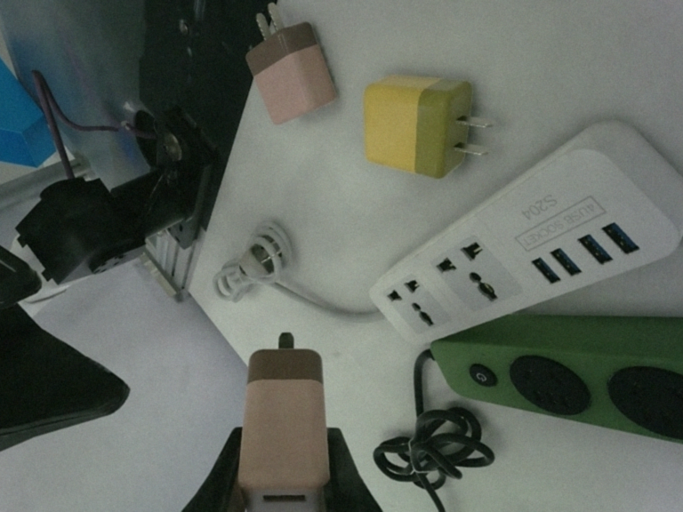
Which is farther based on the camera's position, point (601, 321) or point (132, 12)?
point (132, 12)

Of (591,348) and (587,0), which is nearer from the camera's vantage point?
(587,0)

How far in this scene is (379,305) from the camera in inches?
10.66

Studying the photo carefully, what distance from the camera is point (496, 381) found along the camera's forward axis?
0.784 feet

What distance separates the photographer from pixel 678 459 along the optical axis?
0.23 m

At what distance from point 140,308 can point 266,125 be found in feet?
1.54

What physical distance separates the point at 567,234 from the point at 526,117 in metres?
0.06

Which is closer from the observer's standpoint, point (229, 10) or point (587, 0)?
point (587, 0)

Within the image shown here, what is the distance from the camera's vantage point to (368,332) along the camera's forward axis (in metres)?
0.35

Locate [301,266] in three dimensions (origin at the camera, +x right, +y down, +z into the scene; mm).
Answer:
(-39, 10, 372)

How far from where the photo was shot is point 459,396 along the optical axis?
31.9 centimetres

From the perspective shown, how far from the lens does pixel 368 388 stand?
407 millimetres

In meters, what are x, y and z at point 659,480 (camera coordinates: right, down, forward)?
(0.173, 0.124, 0.242)

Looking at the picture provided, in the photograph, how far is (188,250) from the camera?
0.56m

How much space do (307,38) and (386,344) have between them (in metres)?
0.24

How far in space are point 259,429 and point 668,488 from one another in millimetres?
248

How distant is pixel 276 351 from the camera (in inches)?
5.50
